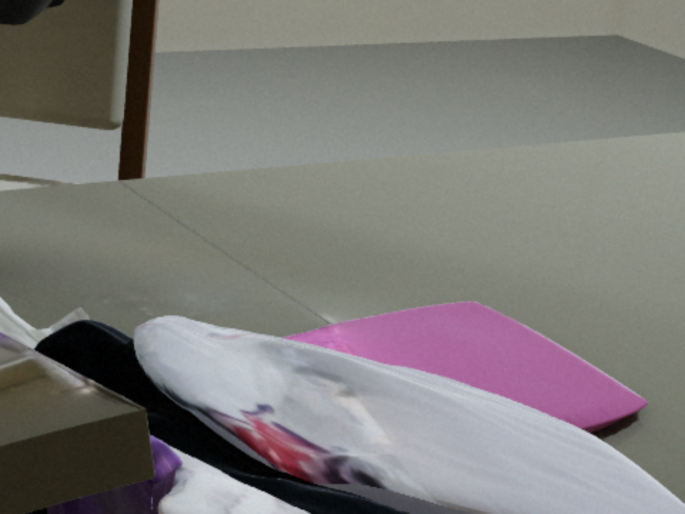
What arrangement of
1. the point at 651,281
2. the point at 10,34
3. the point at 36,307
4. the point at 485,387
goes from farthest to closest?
the point at 10,34, the point at 651,281, the point at 36,307, the point at 485,387

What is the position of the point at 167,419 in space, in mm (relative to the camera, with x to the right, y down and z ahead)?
(-95, 88, 902)

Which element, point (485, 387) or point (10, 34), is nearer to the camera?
point (485, 387)

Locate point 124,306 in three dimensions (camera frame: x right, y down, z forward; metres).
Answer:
(-0.171, 0.039, 1.307)

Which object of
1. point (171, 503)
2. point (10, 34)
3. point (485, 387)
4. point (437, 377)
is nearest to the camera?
point (171, 503)

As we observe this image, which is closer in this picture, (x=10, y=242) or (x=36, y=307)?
(x=36, y=307)

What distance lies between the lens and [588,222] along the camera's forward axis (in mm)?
1652

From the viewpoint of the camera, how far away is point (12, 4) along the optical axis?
4.079 feet

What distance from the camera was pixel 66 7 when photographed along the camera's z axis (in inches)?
93.52

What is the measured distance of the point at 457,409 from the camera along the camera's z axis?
3.180 ft

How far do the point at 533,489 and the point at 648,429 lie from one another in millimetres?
339

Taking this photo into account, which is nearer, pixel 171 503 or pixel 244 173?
pixel 171 503

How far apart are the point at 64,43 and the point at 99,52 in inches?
1.99

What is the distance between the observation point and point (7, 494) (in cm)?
74.7

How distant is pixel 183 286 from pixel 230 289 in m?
0.039

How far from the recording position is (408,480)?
860 mm

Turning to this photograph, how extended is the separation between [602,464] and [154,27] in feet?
5.104

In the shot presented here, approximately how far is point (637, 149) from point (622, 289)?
0.487 meters

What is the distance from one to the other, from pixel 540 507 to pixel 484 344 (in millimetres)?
402

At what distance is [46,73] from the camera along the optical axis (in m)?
2.409

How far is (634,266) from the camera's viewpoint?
1.542 metres

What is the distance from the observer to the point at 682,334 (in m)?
1.393

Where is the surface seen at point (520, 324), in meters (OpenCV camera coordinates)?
(0.141, 0.054, 1.327)
